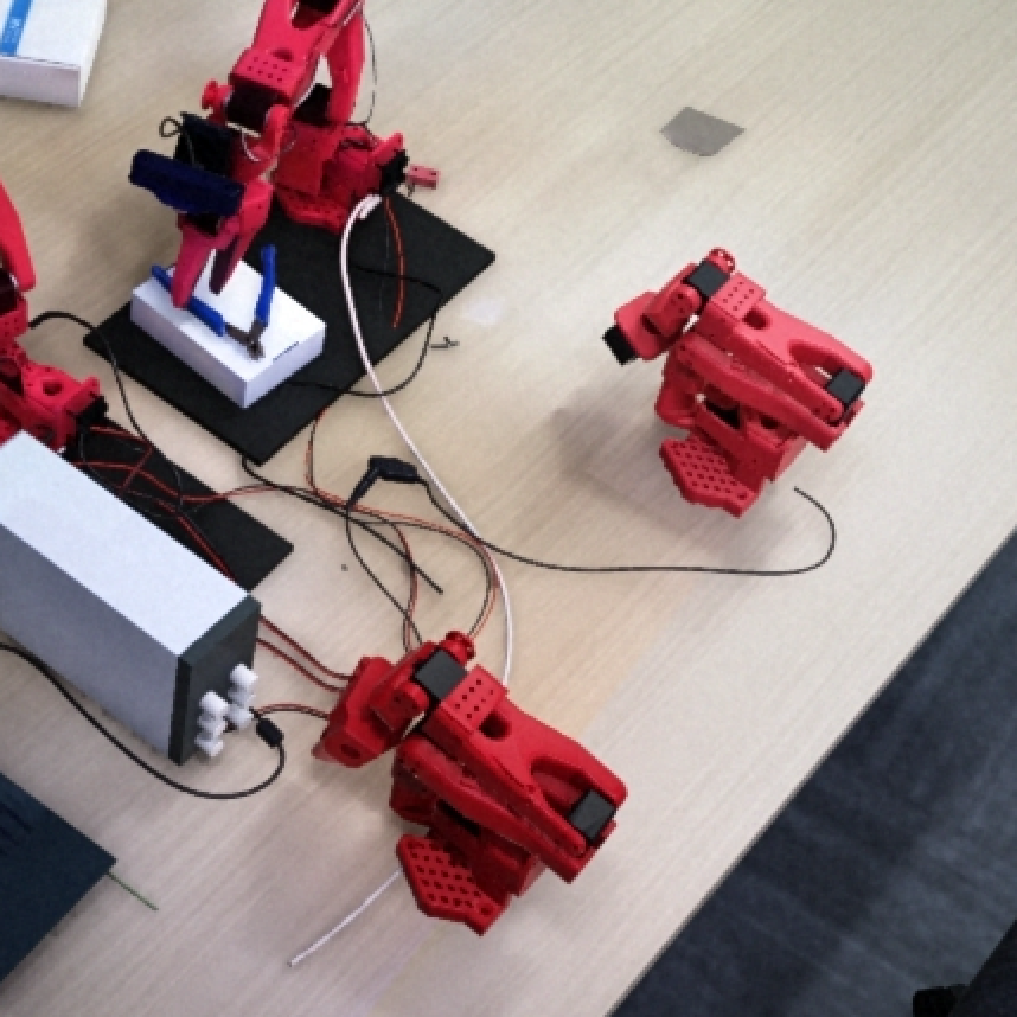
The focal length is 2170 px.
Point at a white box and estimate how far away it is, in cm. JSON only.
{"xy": [157, 318], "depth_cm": 175.1}
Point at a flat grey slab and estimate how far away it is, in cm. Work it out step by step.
Position in the image: (702, 131)
Opposite edges: (668, 121), (727, 144)
Span in pixels = sqrt((727 - 668)^2 + (144 - 121)^2) = 63 px
Real span: about 5.9 cm
Distance = focal length * real span / span in pixels = 2170 * 5.9 / 63 = 203.2 cm
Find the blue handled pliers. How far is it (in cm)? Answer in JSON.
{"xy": [235, 333], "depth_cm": 173.1}
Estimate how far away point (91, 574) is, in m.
1.46
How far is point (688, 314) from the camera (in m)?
1.66
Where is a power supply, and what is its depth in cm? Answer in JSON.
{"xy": [186, 672], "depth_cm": 143.8}
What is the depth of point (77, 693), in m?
1.57
